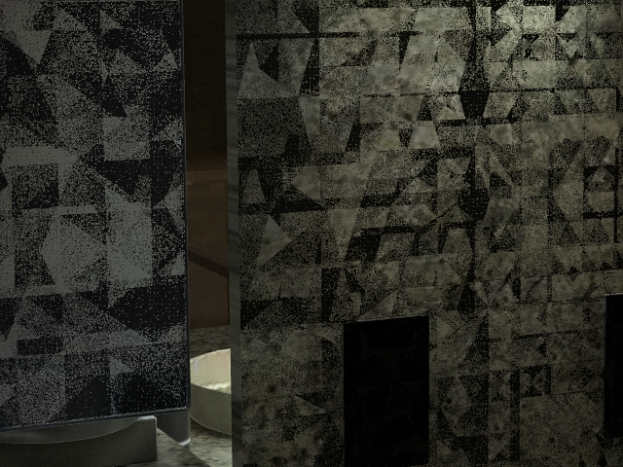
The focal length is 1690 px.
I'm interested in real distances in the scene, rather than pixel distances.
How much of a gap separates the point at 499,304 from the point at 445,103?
157mm

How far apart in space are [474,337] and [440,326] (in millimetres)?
28

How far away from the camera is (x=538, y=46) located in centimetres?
125.7

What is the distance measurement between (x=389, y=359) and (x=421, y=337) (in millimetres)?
31

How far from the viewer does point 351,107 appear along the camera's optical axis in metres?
1.228

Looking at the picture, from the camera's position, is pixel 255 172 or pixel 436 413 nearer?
pixel 255 172

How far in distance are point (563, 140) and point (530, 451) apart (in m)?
0.242

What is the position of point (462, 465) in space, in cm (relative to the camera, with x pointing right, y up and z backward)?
(11.7, -18.0, -130.5)

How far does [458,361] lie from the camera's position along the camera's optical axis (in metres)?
1.291

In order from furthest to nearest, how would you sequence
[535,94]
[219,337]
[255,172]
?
[219,337]
[535,94]
[255,172]

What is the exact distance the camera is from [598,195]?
132.0 cm

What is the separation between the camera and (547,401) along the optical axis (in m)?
1.302

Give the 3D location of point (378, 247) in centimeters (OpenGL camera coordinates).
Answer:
(4.9, -1.0, -122.7)

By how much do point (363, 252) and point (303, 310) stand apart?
62 millimetres

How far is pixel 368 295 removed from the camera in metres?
1.229

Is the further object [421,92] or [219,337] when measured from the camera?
[219,337]

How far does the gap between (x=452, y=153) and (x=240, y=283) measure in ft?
0.602

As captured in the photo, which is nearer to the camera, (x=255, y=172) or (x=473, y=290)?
(x=255, y=172)

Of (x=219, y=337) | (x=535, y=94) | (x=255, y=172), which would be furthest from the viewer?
(x=219, y=337)

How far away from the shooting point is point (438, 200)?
1242 millimetres

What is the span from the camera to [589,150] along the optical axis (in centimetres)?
131.1

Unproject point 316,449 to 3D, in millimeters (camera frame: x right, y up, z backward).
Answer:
(4, -160, -1254)

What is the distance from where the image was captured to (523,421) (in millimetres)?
1321
